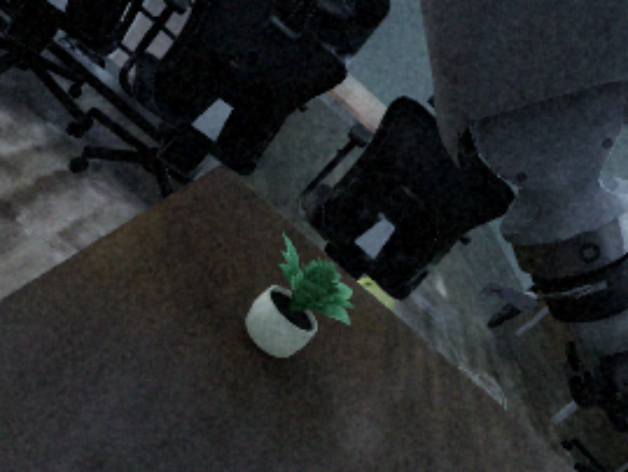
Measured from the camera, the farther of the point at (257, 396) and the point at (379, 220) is the point at (379, 220).
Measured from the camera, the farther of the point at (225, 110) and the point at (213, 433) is the point at (225, 110).
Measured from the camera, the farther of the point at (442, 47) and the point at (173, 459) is the point at (173, 459).
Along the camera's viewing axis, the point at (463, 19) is 27.1 centimeters out.
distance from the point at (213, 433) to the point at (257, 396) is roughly 8.0 centimeters
